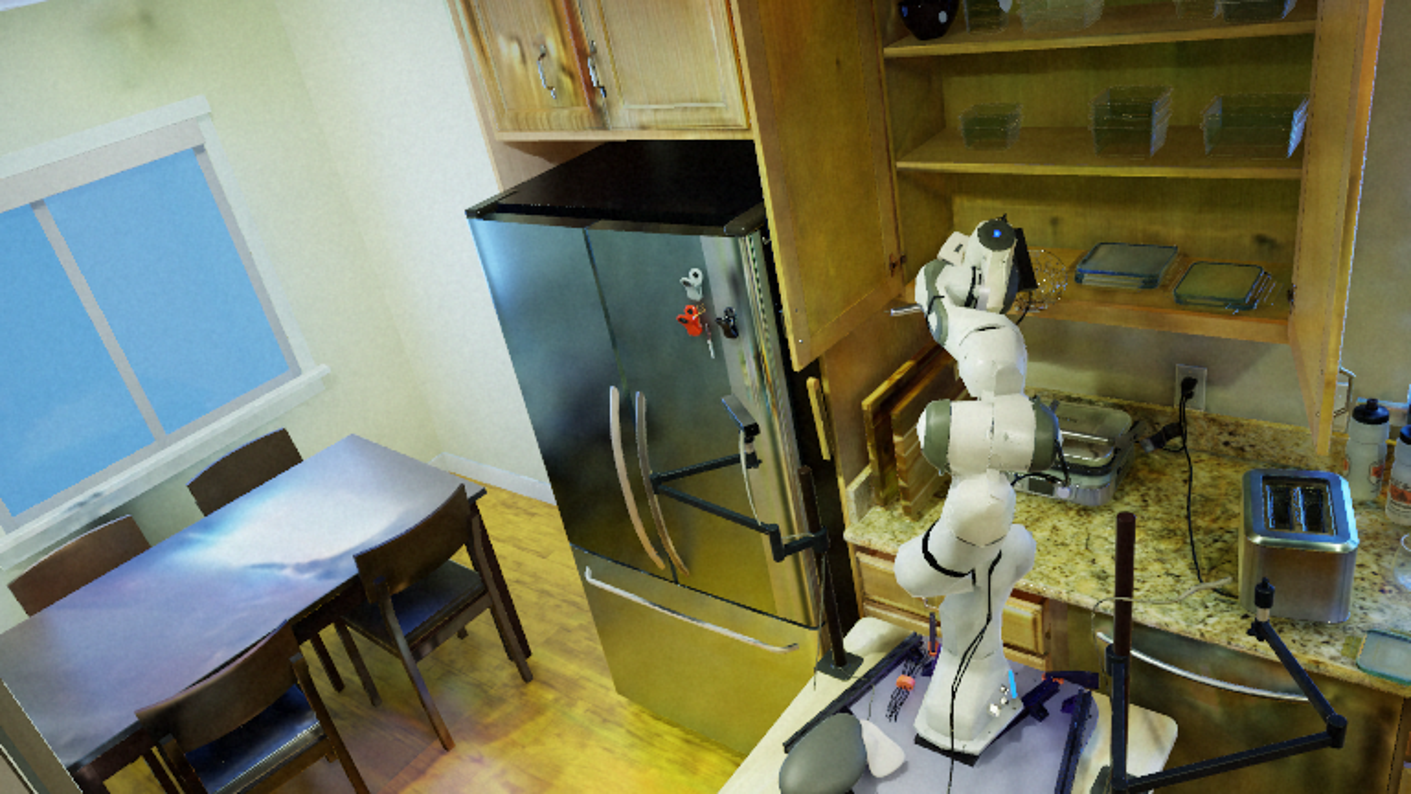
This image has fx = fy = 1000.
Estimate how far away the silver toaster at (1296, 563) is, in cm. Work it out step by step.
Actual size ≈ 30.3 cm
Endpoints: (1292, 619), (1303, 470)
Size in pixels = √((1303 − 1292)² + (619 − 470)²) = 149 px
Distance from the camera = focal length × actual size / size in pixels = 1000 × 30.3 / 149 = 203.4 cm
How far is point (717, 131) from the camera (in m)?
2.179
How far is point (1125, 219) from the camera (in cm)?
231.5
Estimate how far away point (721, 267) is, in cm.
209.0
